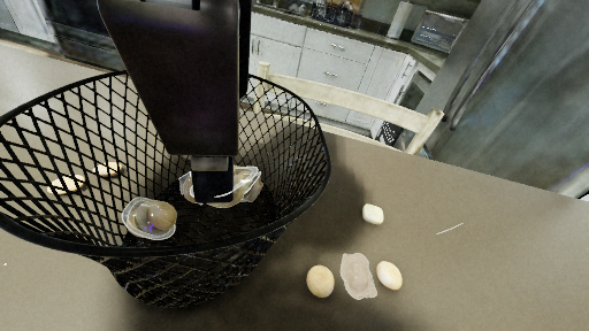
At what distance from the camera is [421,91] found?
1.43 m

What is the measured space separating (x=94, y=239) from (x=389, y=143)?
156.9cm

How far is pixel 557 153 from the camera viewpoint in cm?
47.6

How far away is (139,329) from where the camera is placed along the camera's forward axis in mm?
136

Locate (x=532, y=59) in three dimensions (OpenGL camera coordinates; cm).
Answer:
(63.8, 28.6, -58.0)

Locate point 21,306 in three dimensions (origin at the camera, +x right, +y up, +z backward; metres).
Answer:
(-0.168, -0.087, -0.133)

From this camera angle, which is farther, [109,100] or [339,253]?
[339,253]

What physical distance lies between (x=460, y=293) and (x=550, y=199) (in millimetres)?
340

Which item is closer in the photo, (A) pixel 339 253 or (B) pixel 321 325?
(B) pixel 321 325

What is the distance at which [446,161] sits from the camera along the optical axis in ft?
2.62

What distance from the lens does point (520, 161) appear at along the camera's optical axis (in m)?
0.55

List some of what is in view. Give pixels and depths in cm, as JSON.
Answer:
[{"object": "black wire basket", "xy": [108, 255], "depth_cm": 6.5}, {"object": "bun", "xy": [384, 274], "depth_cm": 18.8}, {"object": "empty wrapper", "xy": [356, 268], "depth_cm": 18.5}, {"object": "wooden chair", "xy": [420, 126], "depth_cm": 51.7}]

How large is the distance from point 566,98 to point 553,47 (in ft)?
0.50

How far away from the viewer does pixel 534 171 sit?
51.1cm

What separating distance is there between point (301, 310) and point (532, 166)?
676 mm

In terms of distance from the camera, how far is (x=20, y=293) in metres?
0.14

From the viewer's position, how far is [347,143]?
378mm
